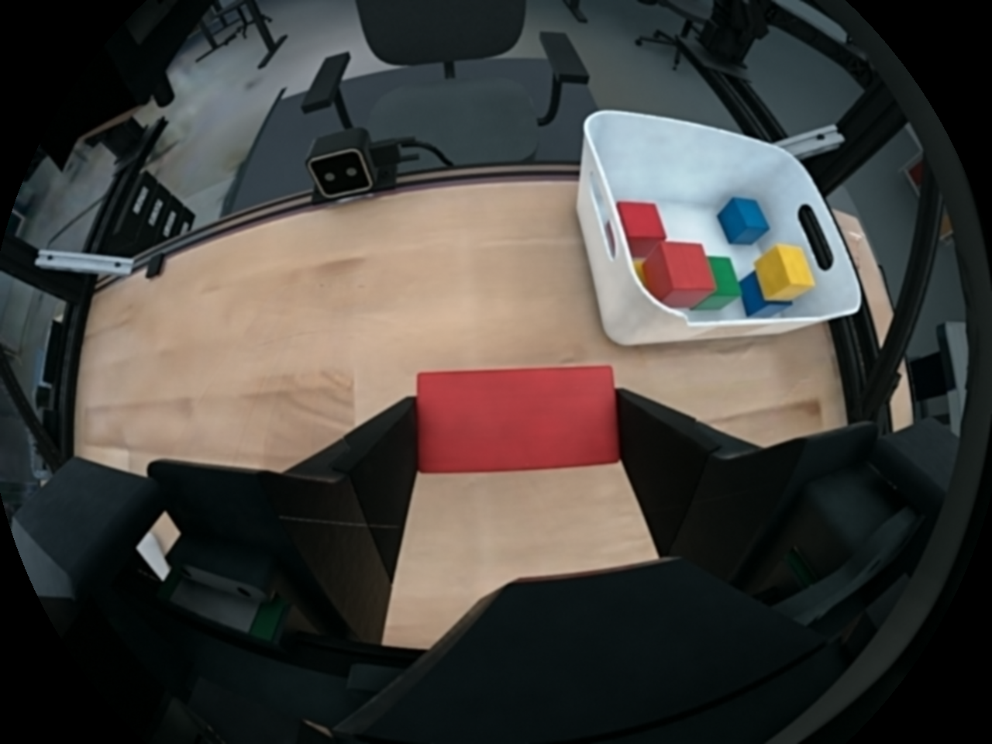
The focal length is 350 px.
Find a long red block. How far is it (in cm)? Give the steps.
Location: (534, 439)
Edge pixels: (417, 423), (616, 416)
Size in pixels = sqrt((616 - 417)^2 + (423 - 416)^2) = 199 px
Real size ≈ 5.9 cm
Depth = focal length * real size / size in pixels = 350 * 5.9 / 199 = 10.4 cm
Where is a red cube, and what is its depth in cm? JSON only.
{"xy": [690, 284], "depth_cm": 16.3}
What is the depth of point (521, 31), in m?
0.663
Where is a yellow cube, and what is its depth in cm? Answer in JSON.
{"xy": [782, 271], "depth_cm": 17.1}
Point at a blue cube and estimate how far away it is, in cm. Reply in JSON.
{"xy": [738, 216], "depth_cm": 21.3}
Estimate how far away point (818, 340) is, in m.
0.223
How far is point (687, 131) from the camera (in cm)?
17.2
